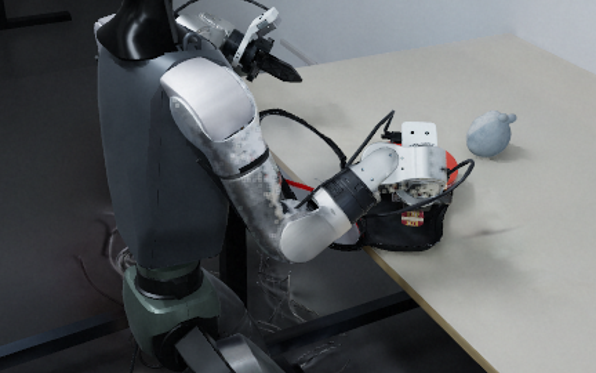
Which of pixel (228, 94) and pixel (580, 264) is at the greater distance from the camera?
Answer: Pixel (580, 264) is more distant.
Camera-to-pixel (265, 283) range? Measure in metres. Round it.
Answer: About 2.4 meters from the camera.
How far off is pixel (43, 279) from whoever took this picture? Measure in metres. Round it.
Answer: Estimated at 2.4 meters.
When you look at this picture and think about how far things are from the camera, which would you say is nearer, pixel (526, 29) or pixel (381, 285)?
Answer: Pixel (526, 29), by the look of it.
